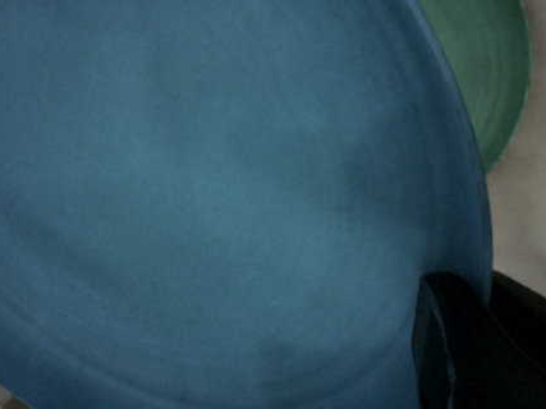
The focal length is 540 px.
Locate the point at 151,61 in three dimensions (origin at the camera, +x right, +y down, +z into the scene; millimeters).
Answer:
(-29, -34, 129)

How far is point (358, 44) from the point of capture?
0.10 meters

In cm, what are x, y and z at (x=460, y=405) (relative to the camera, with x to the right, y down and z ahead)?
(2.3, 2.4, 6.7)

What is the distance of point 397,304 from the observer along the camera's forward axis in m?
0.14

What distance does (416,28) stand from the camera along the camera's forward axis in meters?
0.09

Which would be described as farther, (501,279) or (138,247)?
(138,247)

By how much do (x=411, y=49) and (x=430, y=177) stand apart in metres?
0.03

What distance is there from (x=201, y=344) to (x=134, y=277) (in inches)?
1.23

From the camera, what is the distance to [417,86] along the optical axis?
0.10m

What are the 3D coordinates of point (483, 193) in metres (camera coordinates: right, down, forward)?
(0.033, -0.002, 0.087)

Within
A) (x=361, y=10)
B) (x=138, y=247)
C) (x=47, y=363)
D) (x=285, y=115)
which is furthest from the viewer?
(x=47, y=363)

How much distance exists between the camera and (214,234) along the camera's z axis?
0.497 feet

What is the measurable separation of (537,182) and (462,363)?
11.30 inches

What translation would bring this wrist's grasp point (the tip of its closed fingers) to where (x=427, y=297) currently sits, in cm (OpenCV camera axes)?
(-0.8, -0.4, -1.3)

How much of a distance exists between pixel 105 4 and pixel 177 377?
12.7 cm

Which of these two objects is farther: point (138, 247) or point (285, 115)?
point (138, 247)

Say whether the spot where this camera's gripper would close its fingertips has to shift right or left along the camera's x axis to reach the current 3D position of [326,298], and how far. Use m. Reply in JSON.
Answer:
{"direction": "left", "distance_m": 0.024}

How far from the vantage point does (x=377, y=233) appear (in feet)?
0.42

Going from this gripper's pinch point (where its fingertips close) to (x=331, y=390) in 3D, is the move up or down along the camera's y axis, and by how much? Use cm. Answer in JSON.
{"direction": "down", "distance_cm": 3.2}

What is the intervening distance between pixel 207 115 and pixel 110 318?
0.321 ft

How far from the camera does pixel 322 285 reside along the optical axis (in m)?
0.15

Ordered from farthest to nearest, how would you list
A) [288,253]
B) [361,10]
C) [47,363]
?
[47,363] > [288,253] > [361,10]

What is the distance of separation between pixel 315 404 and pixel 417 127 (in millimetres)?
95

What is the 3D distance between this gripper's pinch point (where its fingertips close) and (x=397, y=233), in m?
0.02

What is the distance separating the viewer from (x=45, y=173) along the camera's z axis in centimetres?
16.5

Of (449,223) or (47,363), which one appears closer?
(449,223)

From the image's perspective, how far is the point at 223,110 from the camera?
5.06 inches
